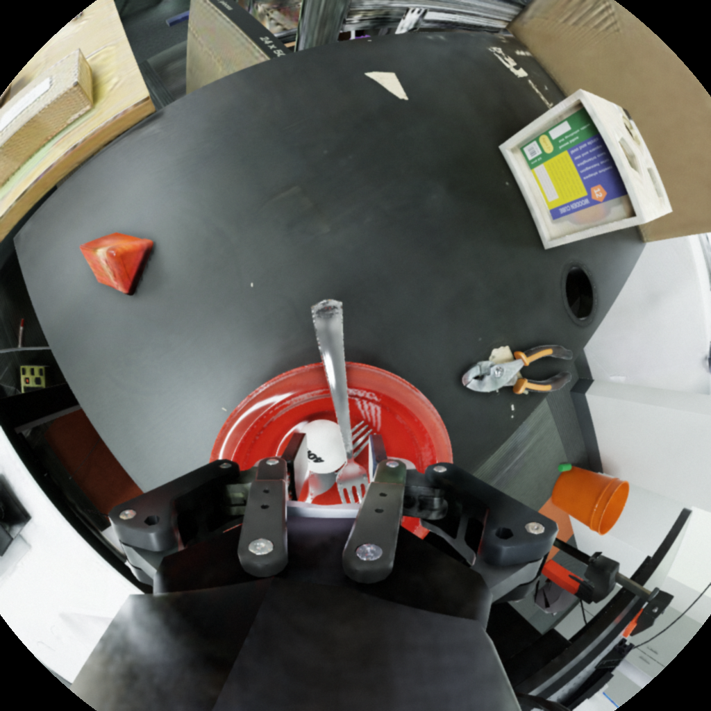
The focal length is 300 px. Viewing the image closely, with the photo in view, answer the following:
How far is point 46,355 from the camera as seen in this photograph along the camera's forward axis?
0.71 metres

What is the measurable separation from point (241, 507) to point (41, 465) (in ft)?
4.45

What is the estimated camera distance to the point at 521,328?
28.9 centimetres

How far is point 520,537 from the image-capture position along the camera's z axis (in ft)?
0.20

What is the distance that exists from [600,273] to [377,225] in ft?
1.15

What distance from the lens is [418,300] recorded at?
10.18 inches

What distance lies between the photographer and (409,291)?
256 millimetres

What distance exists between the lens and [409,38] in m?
0.24

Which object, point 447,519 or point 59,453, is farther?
point 59,453

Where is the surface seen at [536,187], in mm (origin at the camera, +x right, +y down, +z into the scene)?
(210, -195, 271)

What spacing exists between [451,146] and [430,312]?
0.19 m

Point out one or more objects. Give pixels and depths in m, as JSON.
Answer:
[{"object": "red block", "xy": [126, 264], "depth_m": 0.174}, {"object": "pliers", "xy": [504, 372], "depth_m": 0.273}, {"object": "silver utensil", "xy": [332, 360], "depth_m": 0.177}, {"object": "wooden shape sorter cube", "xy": [610, 172], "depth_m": 0.175}, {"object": "orange bucket", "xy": [587, 502], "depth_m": 1.081}, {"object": "flat beige masking tape", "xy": [392, 85], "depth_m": 0.242}]

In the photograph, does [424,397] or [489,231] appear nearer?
[424,397]

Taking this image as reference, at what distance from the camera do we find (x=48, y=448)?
28.09 inches

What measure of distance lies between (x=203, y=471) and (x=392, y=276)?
20.8cm

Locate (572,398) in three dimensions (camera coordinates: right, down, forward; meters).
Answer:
(1.148, 0.230, 1.309)

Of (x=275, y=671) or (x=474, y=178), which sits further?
(x=474, y=178)

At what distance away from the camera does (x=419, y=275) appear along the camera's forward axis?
0.26 metres
